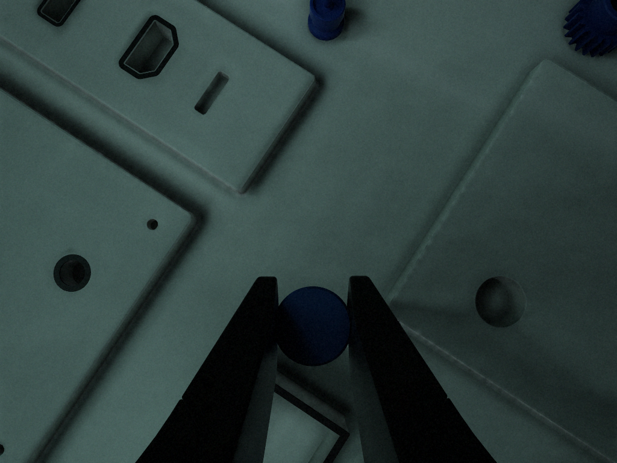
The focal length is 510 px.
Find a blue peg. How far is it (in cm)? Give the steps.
Pixel: (300, 314)
Endpoints: (313, 286), (313, 366)
Apparent size = 366 - 286 = 80 px
Real size ≈ 1.6 cm
Depth = focal length × real size / apparent size = 510 × 1.6 / 80 = 10.2 cm
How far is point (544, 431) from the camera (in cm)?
18.0
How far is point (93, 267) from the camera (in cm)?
17.5
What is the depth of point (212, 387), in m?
0.08
